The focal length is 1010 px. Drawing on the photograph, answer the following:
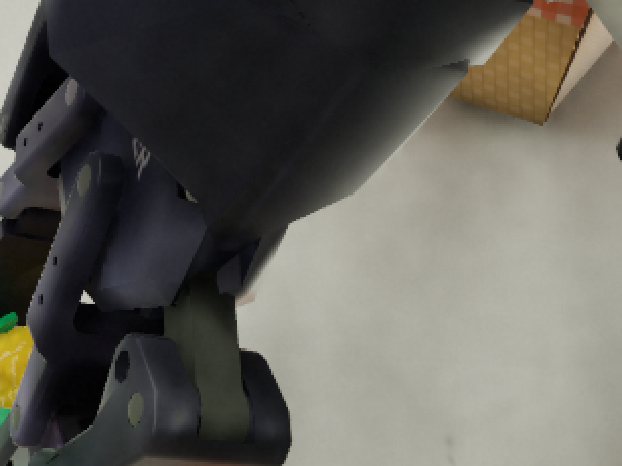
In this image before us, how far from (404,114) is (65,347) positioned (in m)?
0.083

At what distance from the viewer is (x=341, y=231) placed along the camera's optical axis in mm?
375

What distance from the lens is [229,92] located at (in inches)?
5.92

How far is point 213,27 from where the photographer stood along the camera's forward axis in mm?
144

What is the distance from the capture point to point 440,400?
1.038 feet

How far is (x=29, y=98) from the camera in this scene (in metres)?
0.249

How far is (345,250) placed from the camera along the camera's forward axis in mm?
368

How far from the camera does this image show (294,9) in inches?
5.58

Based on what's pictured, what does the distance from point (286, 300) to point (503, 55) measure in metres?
0.129

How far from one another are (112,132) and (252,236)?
4.2 cm

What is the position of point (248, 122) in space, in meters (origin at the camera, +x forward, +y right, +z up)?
(0.154, -0.010, 0.017)

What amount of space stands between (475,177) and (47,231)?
19.1 cm

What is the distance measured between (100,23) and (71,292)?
60 millimetres

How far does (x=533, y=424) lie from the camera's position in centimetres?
30.9

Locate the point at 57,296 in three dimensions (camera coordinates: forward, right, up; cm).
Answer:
(19.1, -4.9, -1.2)

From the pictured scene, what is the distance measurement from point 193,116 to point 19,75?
11.4 cm

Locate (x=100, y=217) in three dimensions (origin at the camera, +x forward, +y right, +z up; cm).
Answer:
(18.6, -3.9, 0.3)

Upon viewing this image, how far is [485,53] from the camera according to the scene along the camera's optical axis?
164mm
